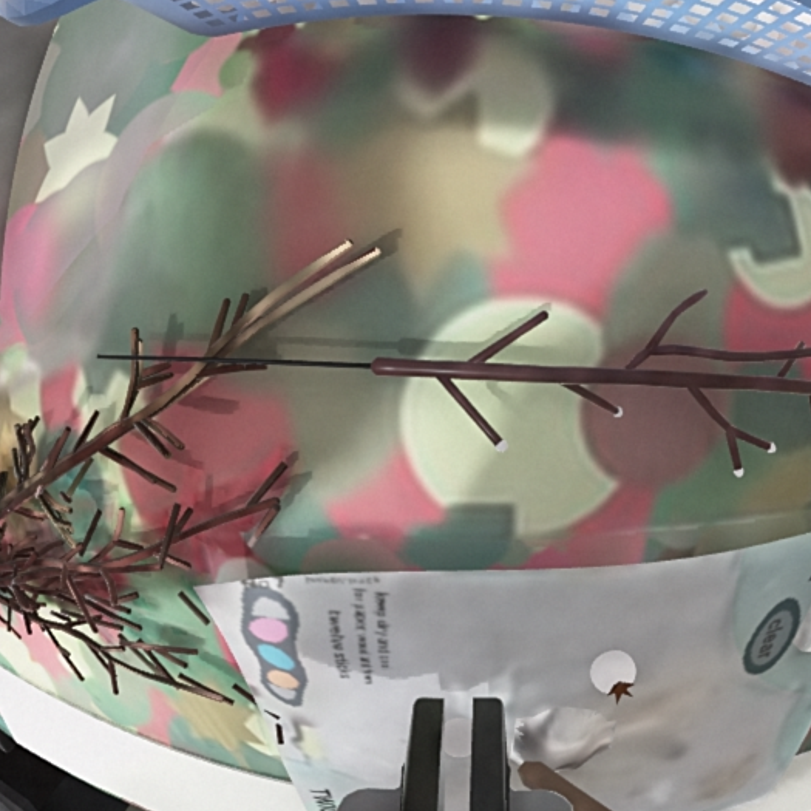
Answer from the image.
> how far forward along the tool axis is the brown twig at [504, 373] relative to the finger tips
0.5 inches.
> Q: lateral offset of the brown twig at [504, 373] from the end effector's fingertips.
Right 0.4 inches.
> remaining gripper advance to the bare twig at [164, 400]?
0.4 inches.
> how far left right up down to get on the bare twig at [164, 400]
Left 2.7 inches, then up 3.1 inches.
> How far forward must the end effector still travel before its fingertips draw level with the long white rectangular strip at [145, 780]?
0.8 inches.
